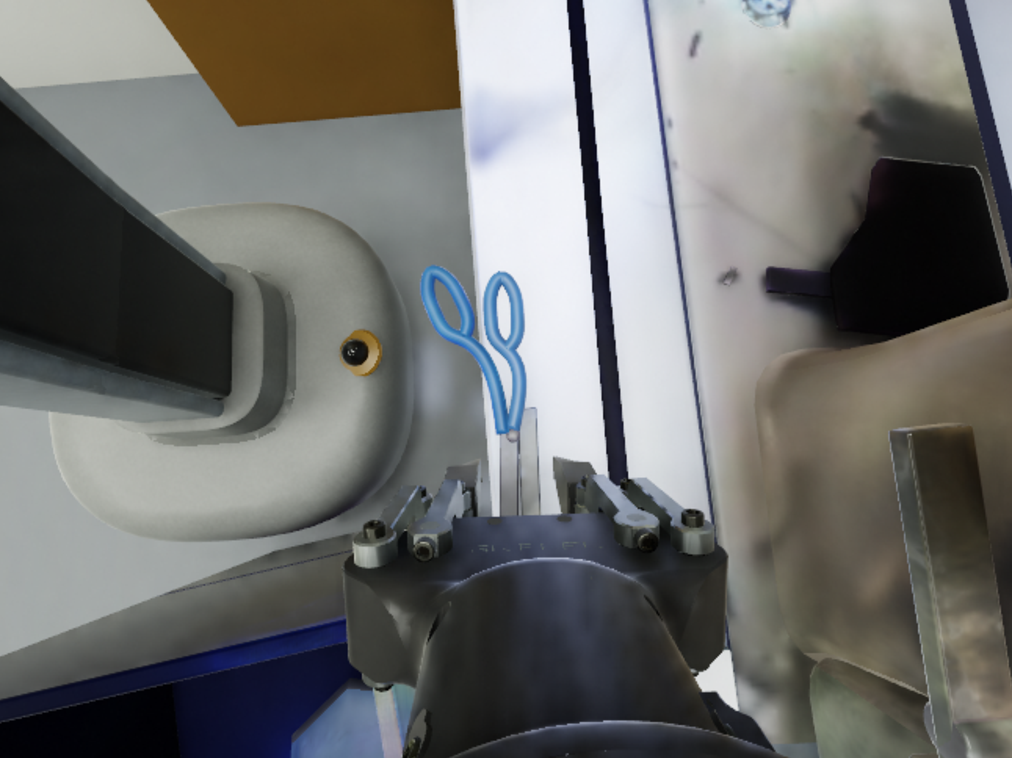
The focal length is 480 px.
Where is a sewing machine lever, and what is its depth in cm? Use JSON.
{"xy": [950, 516], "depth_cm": 12.3}
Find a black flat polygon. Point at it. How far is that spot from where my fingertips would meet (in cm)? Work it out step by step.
Where the fingertips would meet: at (515, 465), depth ≈ 23.3 cm
Black flat polygon: at (915, 237), depth ≈ 25.7 cm
Forward = object depth − fingertip depth = 25.7 − 23.3 = 2.4 cm
Right of the fingertips ≈ 21.4 cm
Down from the fingertips ≈ -11.7 cm
Distance = √(forward² + right² + down²) = √(2.4² + 21.4² + (-11.7)²) = 24.5 cm
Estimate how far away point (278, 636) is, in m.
0.29
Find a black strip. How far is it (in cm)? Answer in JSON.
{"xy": [583, 108], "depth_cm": 27.8}
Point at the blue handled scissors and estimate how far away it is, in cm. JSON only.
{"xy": [511, 442], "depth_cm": 24.8}
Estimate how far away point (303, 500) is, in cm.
71.6
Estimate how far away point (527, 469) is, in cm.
24.9
